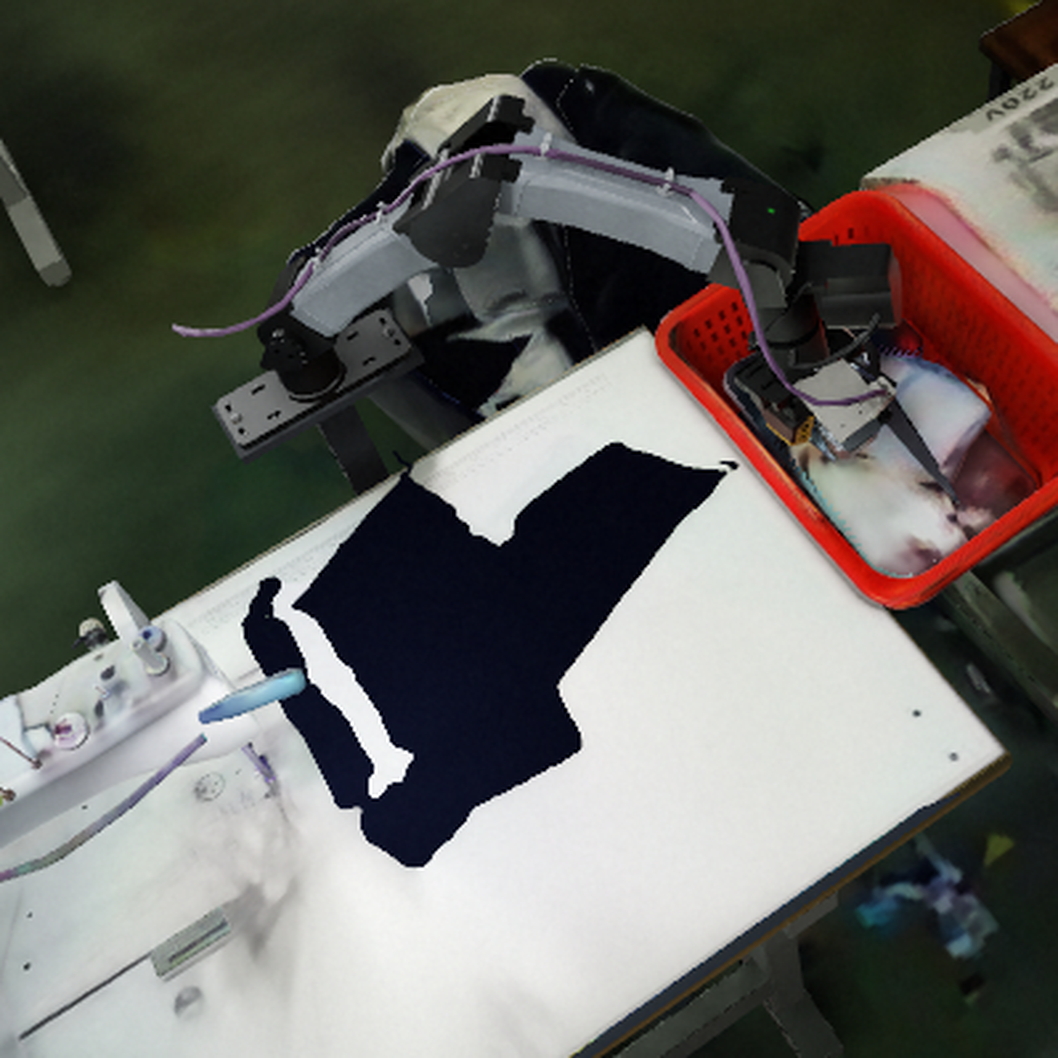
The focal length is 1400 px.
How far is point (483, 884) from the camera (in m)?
1.147
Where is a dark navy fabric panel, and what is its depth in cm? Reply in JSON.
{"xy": [444, 711], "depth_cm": 123.5}
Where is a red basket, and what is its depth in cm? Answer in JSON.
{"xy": [955, 308], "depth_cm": 140.2}
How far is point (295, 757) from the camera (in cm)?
123.3
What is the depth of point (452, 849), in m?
1.167
